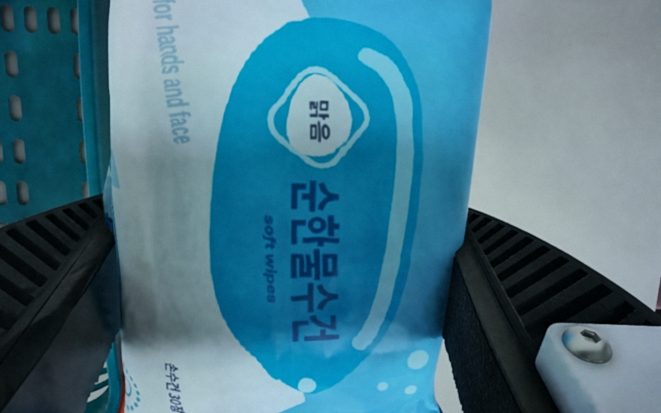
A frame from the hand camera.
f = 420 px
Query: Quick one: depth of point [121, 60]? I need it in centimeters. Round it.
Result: The camera is 8 cm from point [121, 60].
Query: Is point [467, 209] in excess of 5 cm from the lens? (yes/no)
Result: Yes.
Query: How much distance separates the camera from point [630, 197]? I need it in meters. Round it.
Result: The camera is 0.28 m from point [630, 197].
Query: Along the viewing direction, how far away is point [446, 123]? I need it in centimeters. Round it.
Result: Roughly 9 cm.
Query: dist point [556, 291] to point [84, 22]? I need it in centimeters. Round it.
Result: Around 19 cm, point to point.
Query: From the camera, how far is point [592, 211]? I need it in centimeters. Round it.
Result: Roughly 28 cm.
